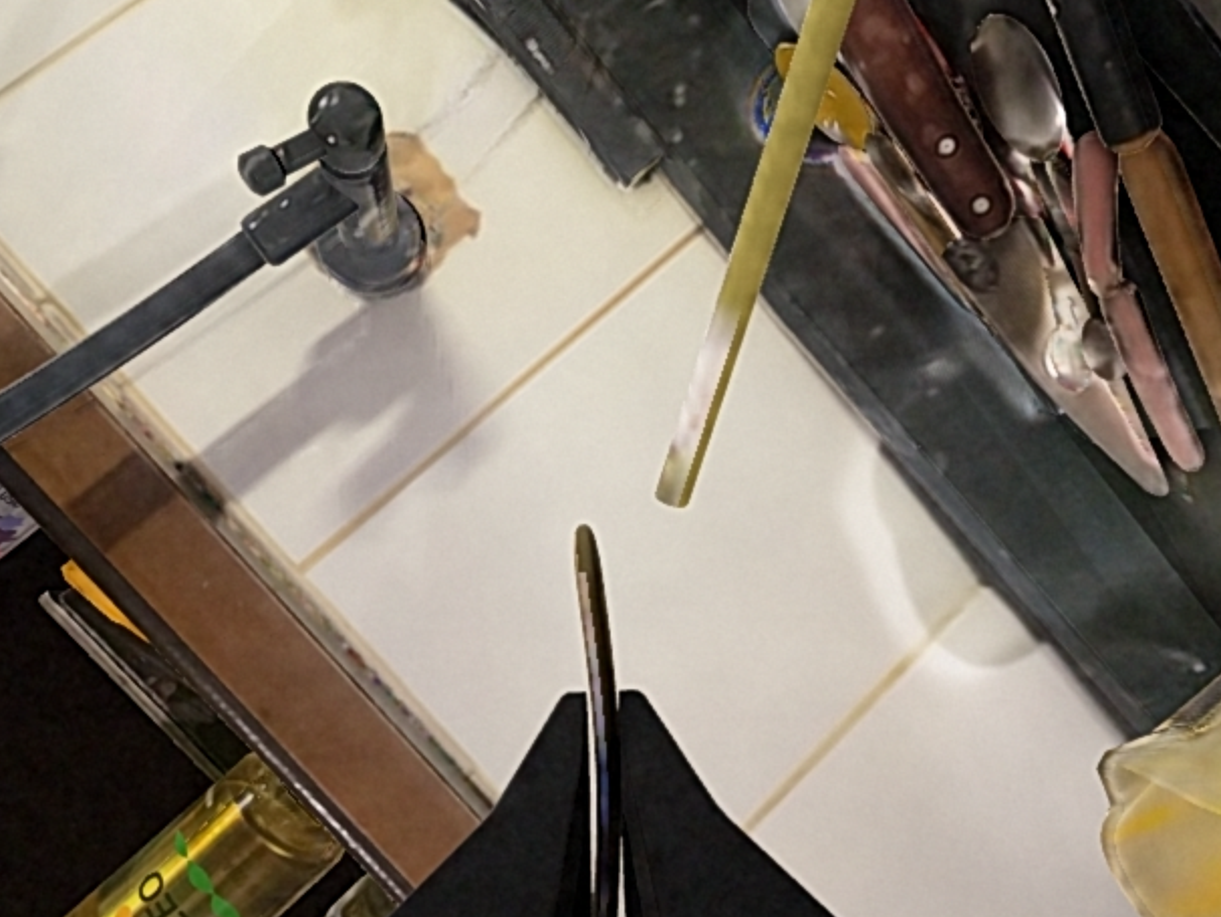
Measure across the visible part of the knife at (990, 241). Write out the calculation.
True size ≈ 4.1 cm
Edges: (949, 267), (1031, 217)
Apparent size = √((1031 - 949)² + (267 - 217)²) = 96 px
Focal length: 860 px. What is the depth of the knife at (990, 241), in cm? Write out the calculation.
Distance from the camera = focal length × true size / apparent size = 860 × 4.1 / 96 = 36.7 cm
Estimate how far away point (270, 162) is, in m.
0.312
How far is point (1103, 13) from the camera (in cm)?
28.3
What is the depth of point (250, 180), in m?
0.313
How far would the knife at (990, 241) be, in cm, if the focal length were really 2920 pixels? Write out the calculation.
Distance from the camera = focal length × true size / apparent size = 2920 × 4.1 / 96 = 124.7 cm
